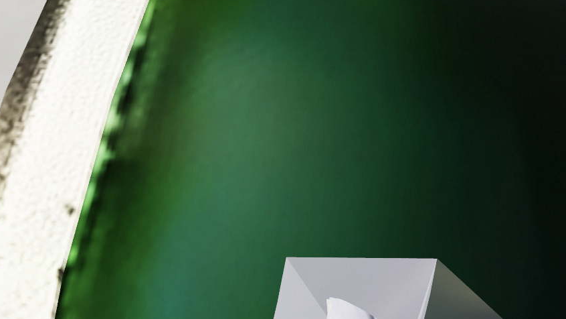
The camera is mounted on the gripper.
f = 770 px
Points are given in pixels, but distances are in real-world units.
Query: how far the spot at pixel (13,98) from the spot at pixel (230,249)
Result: 0.148 m
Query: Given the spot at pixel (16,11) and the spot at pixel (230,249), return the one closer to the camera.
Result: the spot at pixel (230,249)
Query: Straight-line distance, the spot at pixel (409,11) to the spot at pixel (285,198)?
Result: 0.130 m
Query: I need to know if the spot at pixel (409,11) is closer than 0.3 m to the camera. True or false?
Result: false
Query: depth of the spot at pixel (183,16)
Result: 0.428 m
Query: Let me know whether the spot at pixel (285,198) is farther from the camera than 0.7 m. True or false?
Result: false
